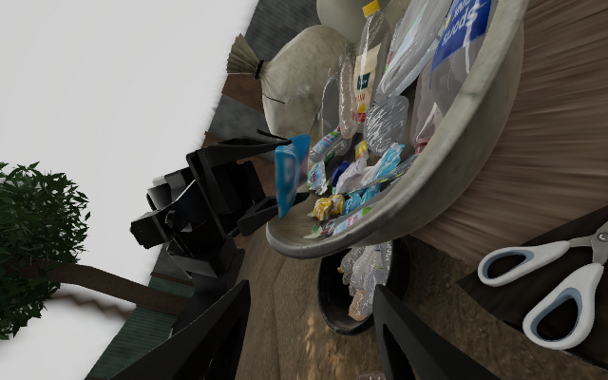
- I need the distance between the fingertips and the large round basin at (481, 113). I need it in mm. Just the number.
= 190
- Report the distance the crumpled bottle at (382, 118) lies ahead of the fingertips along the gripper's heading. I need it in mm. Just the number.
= 392
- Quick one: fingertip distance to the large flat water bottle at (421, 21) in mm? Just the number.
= 434
